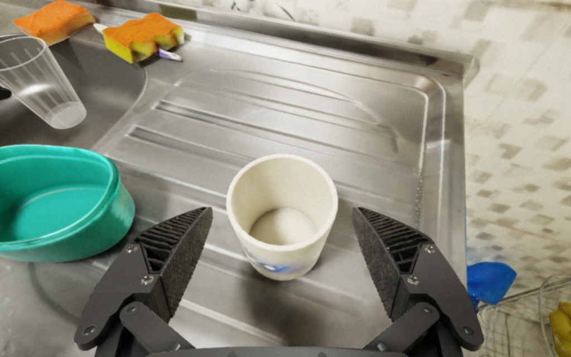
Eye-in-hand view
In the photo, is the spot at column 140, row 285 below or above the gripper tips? below
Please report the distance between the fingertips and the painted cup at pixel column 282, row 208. 0.074 m
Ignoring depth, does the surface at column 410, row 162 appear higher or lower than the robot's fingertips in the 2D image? higher
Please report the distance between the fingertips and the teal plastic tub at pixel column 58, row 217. 0.237 m
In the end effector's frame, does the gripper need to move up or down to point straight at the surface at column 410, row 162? down
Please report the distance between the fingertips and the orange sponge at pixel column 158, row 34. 0.375 m
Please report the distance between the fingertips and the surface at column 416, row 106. 0.270 m
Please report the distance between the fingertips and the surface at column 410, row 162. 0.189 m
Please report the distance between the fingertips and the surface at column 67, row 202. 0.238 m
